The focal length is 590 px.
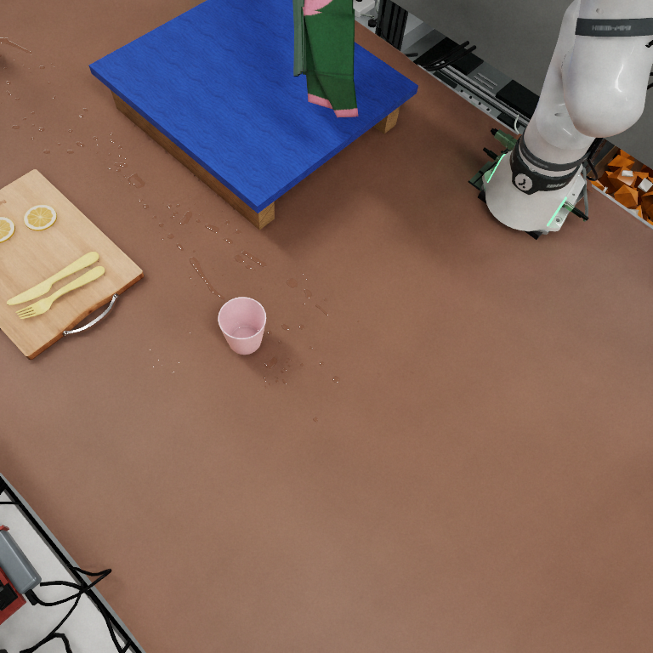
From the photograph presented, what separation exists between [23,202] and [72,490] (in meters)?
0.56

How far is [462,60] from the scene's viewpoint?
7.290 ft

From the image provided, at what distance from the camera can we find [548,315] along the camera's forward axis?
1098 millimetres

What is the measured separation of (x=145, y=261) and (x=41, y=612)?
0.59 meters

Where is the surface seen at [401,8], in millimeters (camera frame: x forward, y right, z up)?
(2139, 272, 1149)

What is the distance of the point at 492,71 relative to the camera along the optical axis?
7.329 ft

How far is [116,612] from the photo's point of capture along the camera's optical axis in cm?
82.9

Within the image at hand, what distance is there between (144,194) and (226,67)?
0.998 ft

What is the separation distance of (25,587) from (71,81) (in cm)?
101.9

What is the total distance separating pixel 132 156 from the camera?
1.20 metres

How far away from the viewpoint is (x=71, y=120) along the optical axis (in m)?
1.24

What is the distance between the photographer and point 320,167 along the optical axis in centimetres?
122.4

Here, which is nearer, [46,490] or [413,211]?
[46,490]

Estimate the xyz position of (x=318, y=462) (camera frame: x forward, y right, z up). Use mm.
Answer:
(944, -13, -217)

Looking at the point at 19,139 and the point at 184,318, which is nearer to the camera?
the point at 184,318

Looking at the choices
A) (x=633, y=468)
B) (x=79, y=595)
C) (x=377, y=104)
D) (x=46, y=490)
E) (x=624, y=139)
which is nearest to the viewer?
(x=79, y=595)

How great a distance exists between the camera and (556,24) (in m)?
1.73
